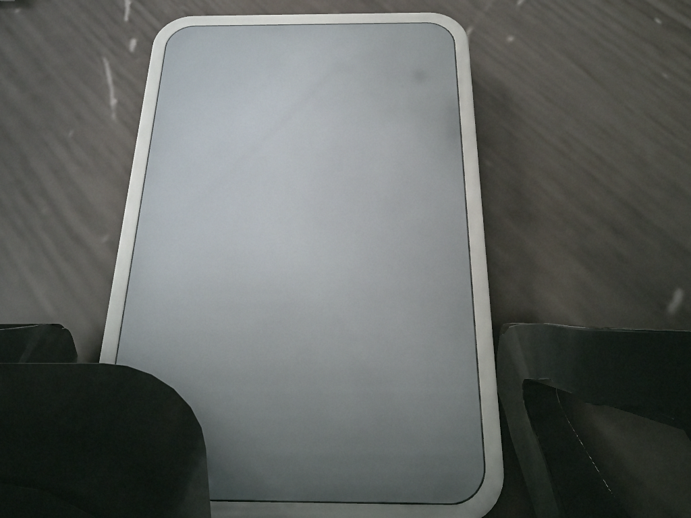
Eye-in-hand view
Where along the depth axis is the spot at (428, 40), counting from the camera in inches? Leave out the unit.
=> 5
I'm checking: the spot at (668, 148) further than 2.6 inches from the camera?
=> Yes
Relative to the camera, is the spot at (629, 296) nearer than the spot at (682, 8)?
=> Yes
